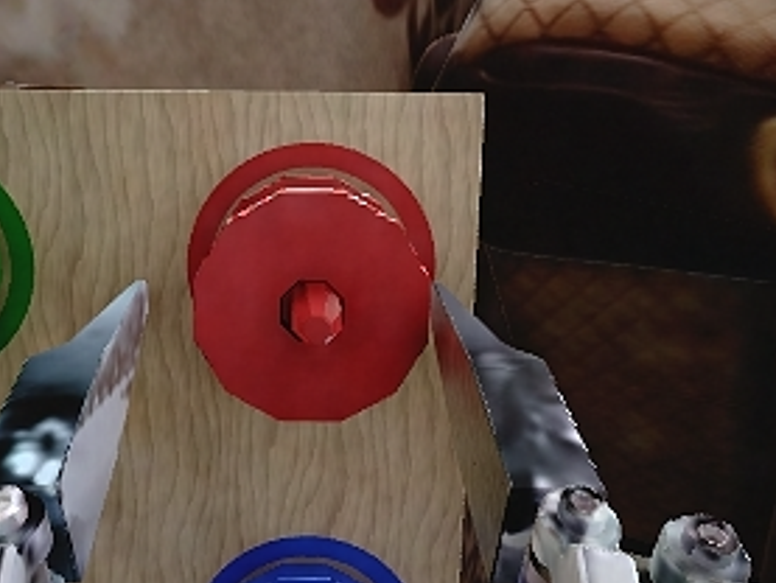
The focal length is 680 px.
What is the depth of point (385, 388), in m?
0.135
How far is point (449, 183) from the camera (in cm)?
16.7
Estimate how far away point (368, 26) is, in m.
0.482
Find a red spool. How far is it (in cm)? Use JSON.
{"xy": [275, 365], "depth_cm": 13.4}
